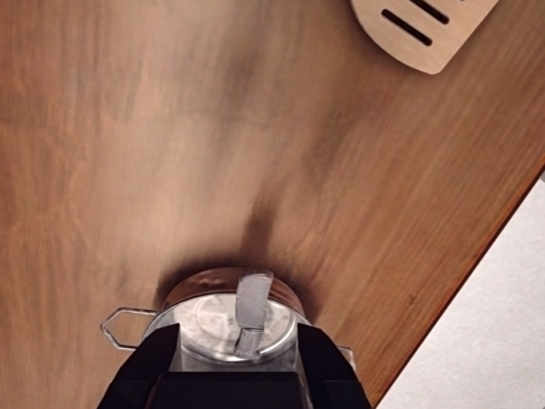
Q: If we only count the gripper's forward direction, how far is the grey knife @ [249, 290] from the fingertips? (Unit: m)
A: Close to 0.056 m.
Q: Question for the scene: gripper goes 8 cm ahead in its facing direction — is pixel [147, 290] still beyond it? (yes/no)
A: yes
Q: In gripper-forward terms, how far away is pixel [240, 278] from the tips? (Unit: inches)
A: 2.0 in in the pointing direction.
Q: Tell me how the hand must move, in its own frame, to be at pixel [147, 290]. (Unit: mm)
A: Move 57 mm to the left, 23 mm down and 108 mm forward.
